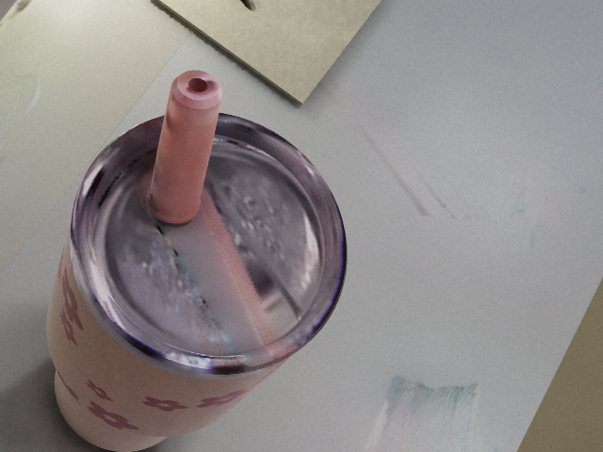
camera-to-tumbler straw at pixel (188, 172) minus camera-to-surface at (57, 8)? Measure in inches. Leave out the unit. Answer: -9.7
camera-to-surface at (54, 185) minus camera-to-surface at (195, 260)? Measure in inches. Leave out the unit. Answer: 7.6
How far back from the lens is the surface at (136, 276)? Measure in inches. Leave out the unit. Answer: 16.9
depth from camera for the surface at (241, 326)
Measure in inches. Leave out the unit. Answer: 17.1
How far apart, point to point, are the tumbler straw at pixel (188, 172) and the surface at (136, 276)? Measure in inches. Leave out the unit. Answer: 1.5
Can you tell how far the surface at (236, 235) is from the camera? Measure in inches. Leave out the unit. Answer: 17.5
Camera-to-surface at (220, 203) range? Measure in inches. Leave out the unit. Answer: 17.6
